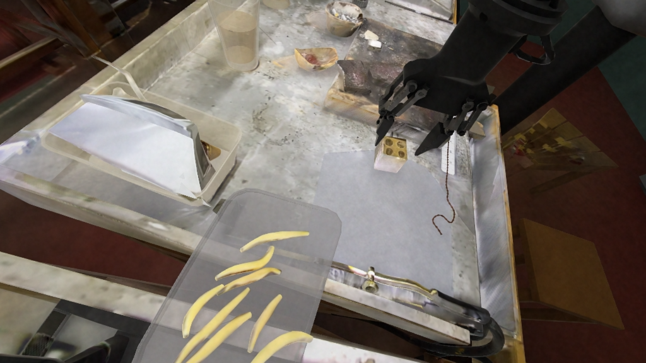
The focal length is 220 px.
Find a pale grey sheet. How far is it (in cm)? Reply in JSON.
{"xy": [402, 196], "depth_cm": 33.5}
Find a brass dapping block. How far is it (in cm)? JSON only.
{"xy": [395, 150], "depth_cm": 33.0}
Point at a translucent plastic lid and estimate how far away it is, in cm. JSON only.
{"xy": [166, 333], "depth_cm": 17.3}
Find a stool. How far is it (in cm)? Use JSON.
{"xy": [586, 288], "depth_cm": 82.5}
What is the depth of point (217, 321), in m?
0.178
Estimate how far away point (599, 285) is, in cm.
84.2
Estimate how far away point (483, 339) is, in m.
0.488
